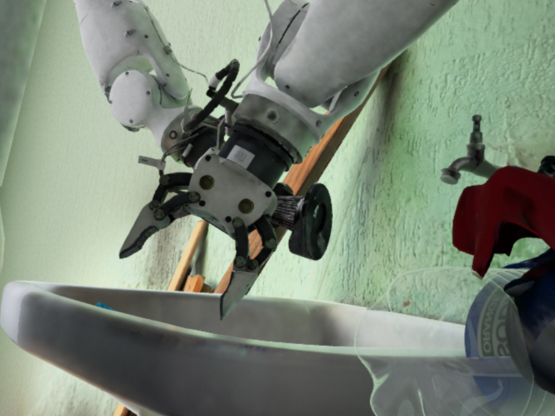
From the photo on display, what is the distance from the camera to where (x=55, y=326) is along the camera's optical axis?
0.414m

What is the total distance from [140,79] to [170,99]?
49 millimetres

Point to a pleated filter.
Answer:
(309, 219)

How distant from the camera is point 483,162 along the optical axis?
2.168ft

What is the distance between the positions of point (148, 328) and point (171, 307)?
0.424 meters

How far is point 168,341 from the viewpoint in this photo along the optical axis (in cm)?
32.5

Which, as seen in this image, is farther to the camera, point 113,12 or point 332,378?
point 113,12

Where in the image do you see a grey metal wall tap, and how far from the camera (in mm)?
(475,147), 659 mm

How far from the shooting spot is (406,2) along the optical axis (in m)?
0.432

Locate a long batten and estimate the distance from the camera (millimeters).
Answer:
(196, 243), 1295 millimeters

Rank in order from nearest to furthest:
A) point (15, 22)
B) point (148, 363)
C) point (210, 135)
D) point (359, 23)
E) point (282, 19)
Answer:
1. point (148, 363)
2. point (15, 22)
3. point (359, 23)
4. point (282, 19)
5. point (210, 135)

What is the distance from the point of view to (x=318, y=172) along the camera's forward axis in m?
0.881

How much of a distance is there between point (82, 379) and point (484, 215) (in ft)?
0.854

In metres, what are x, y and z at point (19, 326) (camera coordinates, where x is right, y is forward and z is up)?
(-0.197, 0.471, -0.091)

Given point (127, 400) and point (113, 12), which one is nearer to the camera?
point (127, 400)

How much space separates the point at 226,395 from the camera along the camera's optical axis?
0.313 metres

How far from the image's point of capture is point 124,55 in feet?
2.772

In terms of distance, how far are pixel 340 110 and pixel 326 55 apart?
6.4cm

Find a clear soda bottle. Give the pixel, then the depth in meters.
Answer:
(462, 381), 0.277 meters

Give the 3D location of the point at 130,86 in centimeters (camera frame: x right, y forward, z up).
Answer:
(-19.5, 82.5, 16.2)

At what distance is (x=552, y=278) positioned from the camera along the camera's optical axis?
284mm
